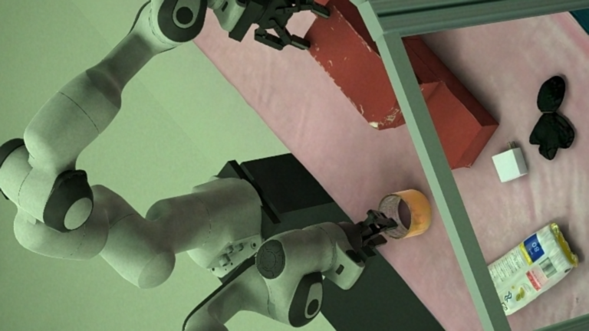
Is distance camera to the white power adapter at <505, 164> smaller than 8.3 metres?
Yes
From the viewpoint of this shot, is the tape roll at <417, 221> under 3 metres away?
No
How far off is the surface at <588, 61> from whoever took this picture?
4.28 metres
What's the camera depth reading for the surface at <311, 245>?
4.35 metres
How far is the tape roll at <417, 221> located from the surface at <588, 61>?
0.48 metres
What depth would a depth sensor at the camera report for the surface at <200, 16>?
4.35 metres
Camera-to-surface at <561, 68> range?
4.32 metres
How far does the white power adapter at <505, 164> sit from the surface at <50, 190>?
0.84 metres
